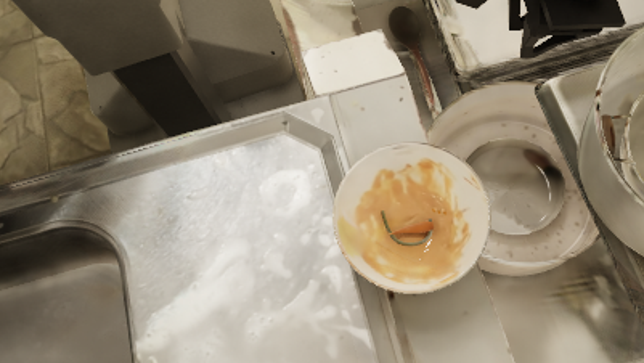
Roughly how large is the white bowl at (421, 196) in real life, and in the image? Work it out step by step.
True size ≈ 17.1 cm
Opposite edges: (332, 217), (491, 217)
Size in the image = 491 - 332 = 159 px
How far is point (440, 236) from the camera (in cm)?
73.0
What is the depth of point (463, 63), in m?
1.182
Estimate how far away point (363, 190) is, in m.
0.727
